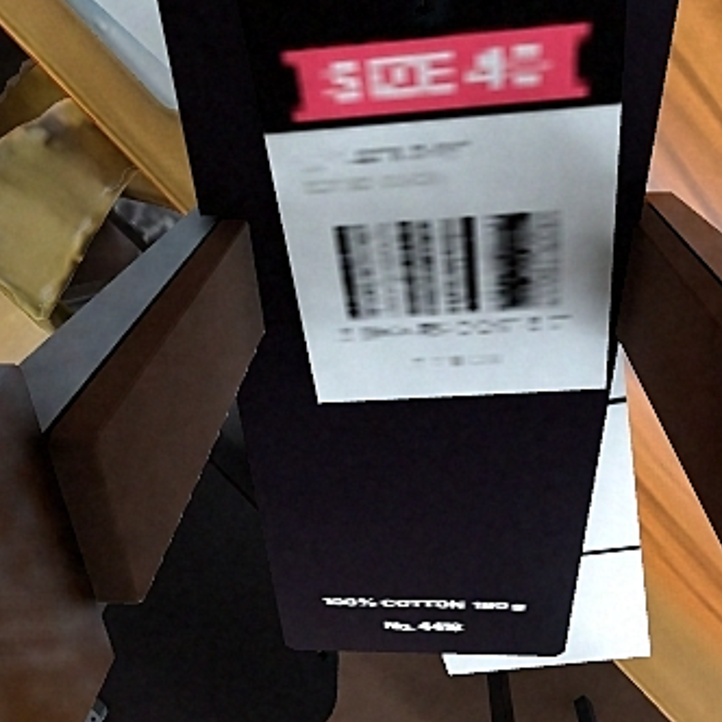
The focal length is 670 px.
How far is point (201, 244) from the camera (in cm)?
6.9
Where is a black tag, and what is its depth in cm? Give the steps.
Position in the image: (362, 129)
Opposite edges: (198, 205), (667, 64)
Size in the image = √((667 − 198)² + (205 − 64)²) = 490 px
Actual size ≈ 5.1 cm
Distance from the camera = focal length × actual size / size in the image = 670 × 5.1 / 490 = 7.0 cm
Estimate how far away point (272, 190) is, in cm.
7.4
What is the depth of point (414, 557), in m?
0.106
